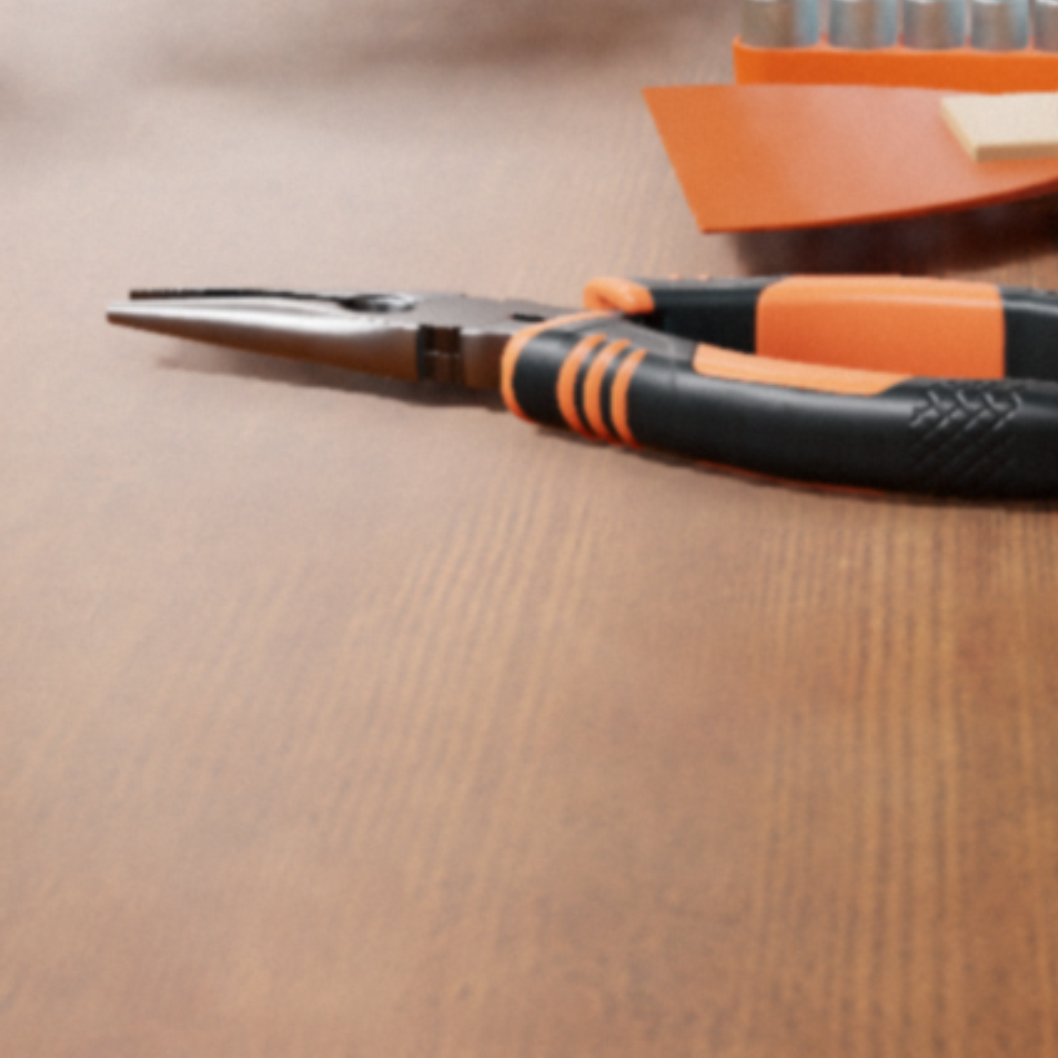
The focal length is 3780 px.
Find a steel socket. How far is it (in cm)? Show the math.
Pixel: (774, 28)
Endpoints: (741, 16), (817, 16)
Size in pixels = 817 − 741 = 76 px
Actual size ≈ 1.5 cm
Depth = focal length × actual size ÷ size in pixels = 3780 × 1.5 ÷ 76 = 74.6 cm
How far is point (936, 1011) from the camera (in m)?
0.388
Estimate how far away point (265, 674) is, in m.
0.477
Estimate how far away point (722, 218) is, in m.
0.631
